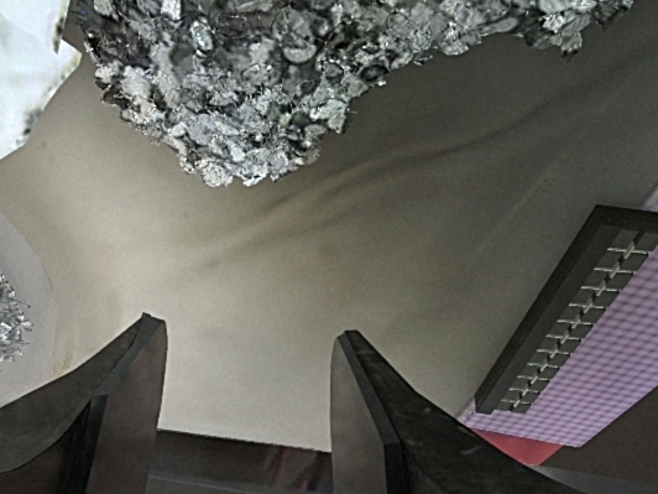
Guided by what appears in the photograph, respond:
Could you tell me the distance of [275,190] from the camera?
0.185 meters

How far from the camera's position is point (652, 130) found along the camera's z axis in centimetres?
17.4

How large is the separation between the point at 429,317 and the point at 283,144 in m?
0.084

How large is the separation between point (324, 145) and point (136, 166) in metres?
0.050

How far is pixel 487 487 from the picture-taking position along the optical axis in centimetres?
7.3

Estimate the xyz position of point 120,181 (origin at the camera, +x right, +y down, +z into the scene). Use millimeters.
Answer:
(-57, -18, 183)

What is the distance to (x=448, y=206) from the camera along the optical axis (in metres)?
0.191

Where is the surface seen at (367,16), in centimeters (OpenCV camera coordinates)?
(0.7, -4.5, 14.6)

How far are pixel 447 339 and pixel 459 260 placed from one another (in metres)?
0.038

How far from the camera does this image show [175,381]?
0.839ft

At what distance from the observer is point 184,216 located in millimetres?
193

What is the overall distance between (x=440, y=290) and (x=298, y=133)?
0.243 ft

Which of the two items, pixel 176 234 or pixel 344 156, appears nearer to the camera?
pixel 344 156

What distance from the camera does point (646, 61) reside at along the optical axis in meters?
0.162

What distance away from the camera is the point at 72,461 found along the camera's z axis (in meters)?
0.083

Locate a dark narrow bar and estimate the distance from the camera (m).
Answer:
(548, 327), 0.214 m

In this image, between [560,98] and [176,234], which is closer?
[560,98]
